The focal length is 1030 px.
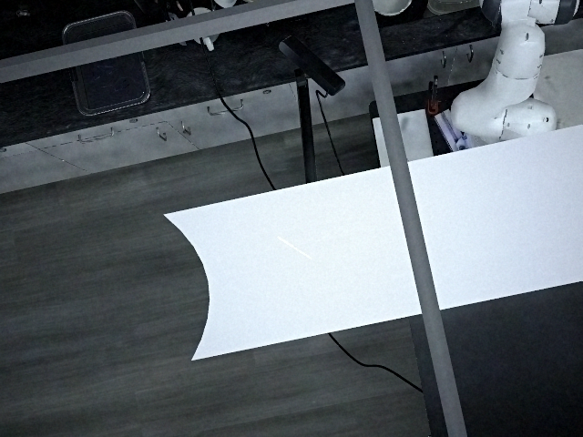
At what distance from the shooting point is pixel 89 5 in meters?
2.94

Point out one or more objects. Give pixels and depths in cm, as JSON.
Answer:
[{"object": "base cabinet door", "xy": [135, 141], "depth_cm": 329.5}]

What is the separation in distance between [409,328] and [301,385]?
43.2 cm

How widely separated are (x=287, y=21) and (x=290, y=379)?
1.42 m

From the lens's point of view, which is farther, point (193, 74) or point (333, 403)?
point (333, 403)

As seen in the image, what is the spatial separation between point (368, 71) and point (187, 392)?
1.40 meters

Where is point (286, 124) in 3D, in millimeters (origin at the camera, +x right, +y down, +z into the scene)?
(-17, -323, 3519)

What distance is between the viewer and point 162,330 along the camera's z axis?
146.17 inches

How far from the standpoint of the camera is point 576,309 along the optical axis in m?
2.86

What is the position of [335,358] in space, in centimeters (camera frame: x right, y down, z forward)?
(15.7, 49.6, 364.6)

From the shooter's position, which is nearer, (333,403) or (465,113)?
(465,113)

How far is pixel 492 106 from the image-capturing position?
7.958 ft

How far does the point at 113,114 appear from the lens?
290.7cm

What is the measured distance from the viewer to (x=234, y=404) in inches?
144.30

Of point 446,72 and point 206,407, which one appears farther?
point 206,407

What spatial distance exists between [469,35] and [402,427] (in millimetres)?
1461

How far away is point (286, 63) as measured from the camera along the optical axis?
2873 mm

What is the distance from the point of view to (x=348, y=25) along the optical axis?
286.6 cm
